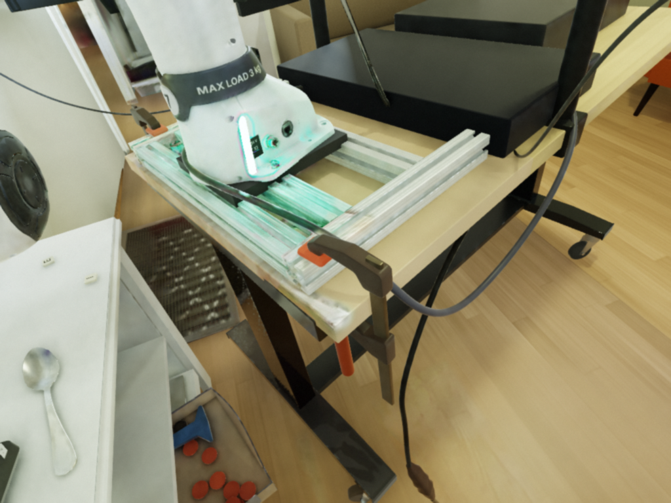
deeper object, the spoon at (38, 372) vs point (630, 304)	point (630, 304)
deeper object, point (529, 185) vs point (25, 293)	point (529, 185)
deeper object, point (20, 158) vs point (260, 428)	point (260, 428)
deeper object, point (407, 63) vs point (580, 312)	point (580, 312)
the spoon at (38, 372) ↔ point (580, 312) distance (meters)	1.34
